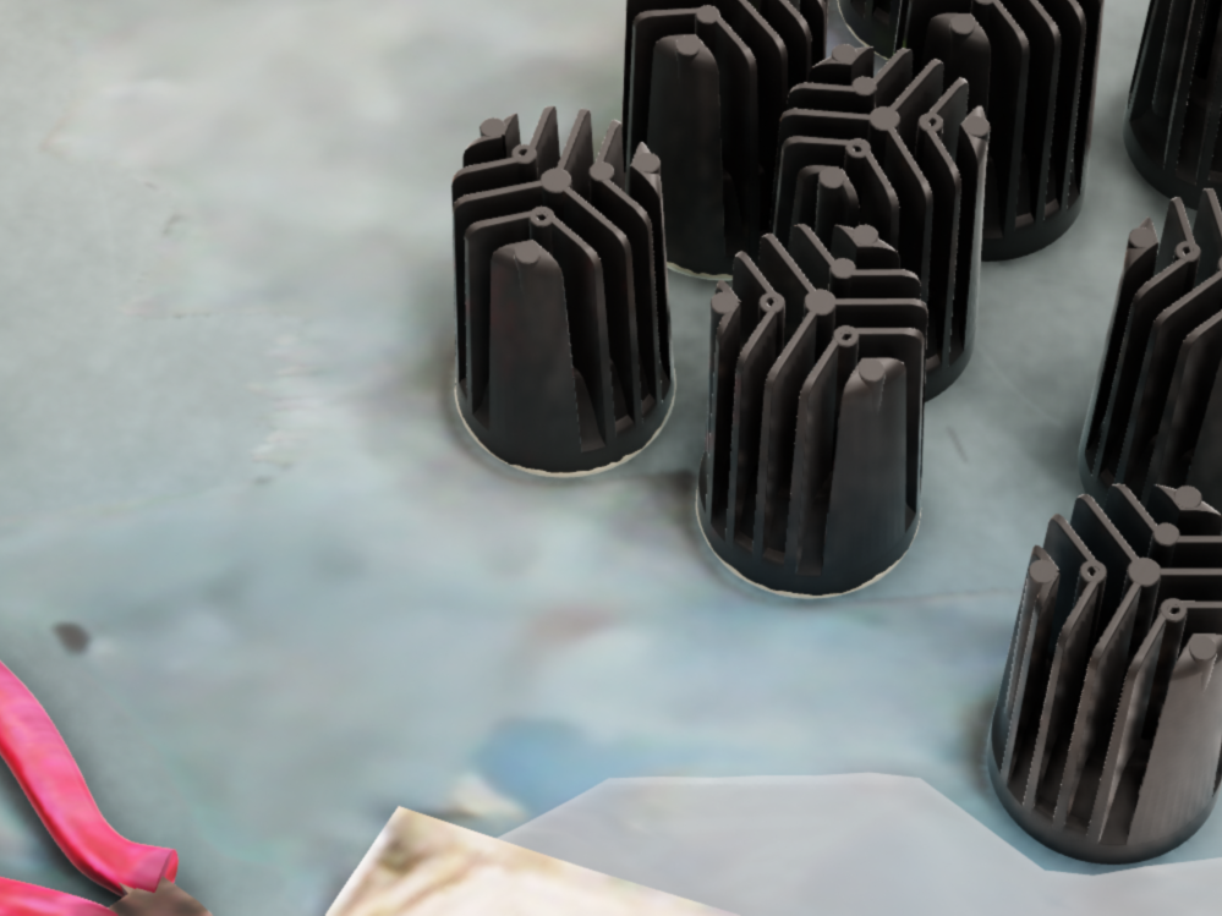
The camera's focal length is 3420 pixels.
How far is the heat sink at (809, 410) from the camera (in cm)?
70.9
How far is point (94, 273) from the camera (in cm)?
79.1
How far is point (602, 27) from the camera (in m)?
0.834
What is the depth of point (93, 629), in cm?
73.6
